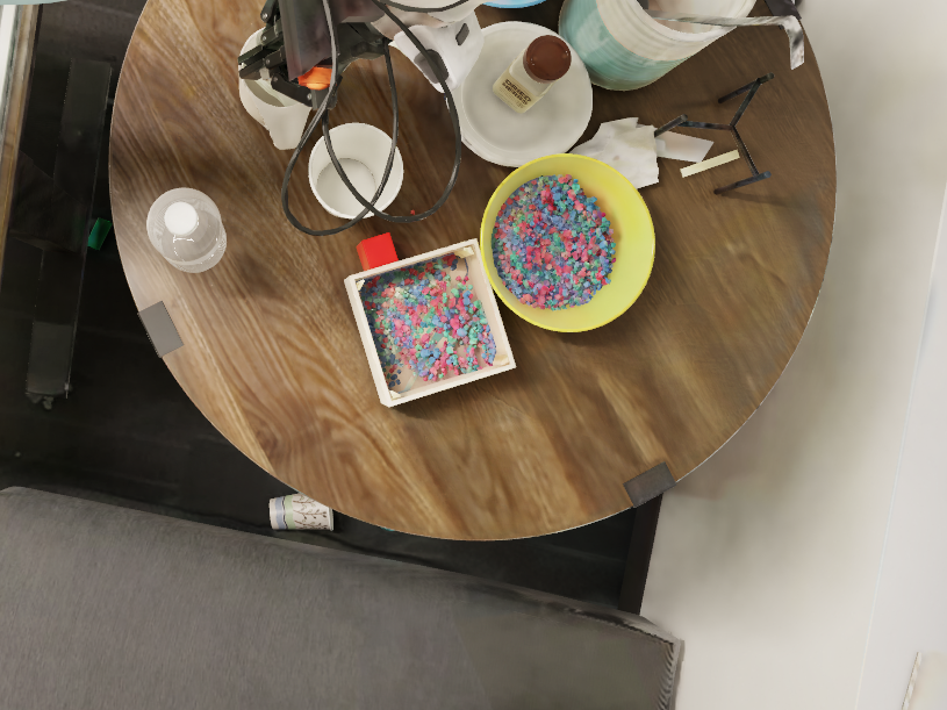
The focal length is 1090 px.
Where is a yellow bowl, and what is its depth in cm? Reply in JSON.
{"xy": [639, 244], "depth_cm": 108.6}
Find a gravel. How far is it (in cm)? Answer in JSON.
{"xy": [551, 237], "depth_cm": 111.0}
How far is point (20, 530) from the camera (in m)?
1.710
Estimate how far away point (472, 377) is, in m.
1.052
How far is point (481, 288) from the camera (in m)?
1.083
